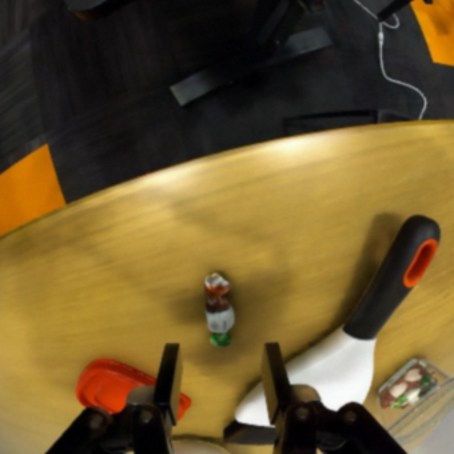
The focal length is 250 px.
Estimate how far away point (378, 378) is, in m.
0.211
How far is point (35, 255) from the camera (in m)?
0.161
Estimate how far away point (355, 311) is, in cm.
15.5
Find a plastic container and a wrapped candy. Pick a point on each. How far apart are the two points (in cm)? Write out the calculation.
Plastic container: pixel (413, 395), depth ≈ 15.9 cm
Wrapped candy: pixel (219, 321), depth ≈ 15.8 cm
Difference in the image plane ≈ 23.4 cm
Depth difference = 15.9 − 15.8 = 0.1 cm
Straight-line distance = √(difference in the image plane² + depth difference²) = √(23.4² + 0.1²) = 23.4 cm
